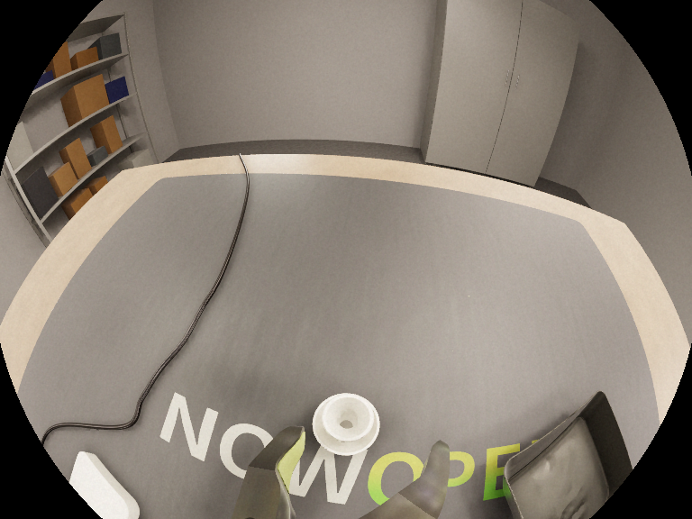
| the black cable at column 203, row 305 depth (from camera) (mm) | 183 |
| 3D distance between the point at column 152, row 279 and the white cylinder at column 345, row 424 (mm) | 234 |
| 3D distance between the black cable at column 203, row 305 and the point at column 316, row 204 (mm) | 173 |
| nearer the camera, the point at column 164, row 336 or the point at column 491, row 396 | point at column 491, row 396 |
